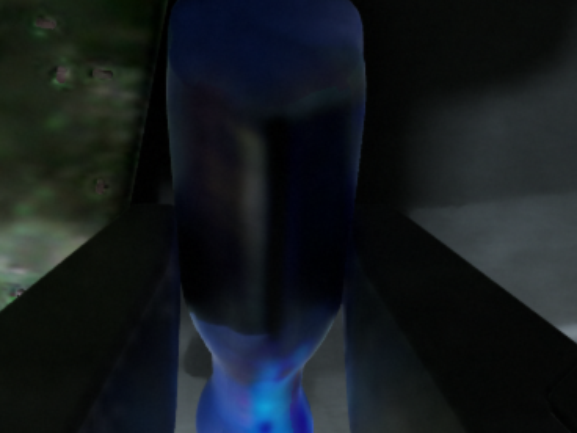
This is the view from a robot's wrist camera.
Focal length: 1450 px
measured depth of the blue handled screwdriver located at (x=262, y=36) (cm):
10.6
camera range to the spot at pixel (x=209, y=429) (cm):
14.8
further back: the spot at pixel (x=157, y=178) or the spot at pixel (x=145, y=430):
spot at pixel (x=157, y=178)
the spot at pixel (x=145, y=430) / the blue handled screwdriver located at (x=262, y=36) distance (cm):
3.0
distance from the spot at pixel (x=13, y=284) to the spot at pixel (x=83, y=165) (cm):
1.8
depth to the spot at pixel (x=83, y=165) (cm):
12.2
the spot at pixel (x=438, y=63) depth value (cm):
12.0
